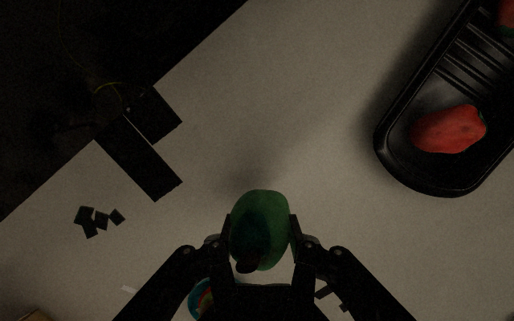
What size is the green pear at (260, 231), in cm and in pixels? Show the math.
True span ~ 6.6 cm
Edge pixels: (260, 189), (260, 271)
Span in the image = 271 - 189 = 82 px
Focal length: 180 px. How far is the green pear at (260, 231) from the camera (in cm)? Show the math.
Distance from the camera = focal length * true span / span in the image = 180 * 6.6 / 82 = 14.5 cm
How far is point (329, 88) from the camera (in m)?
0.213
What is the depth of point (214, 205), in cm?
24.7
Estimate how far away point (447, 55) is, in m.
0.204
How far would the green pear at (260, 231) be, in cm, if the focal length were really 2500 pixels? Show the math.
Distance from the camera = focal length * true span / span in the image = 2500 * 6.6 / 82 = 201.2 cm
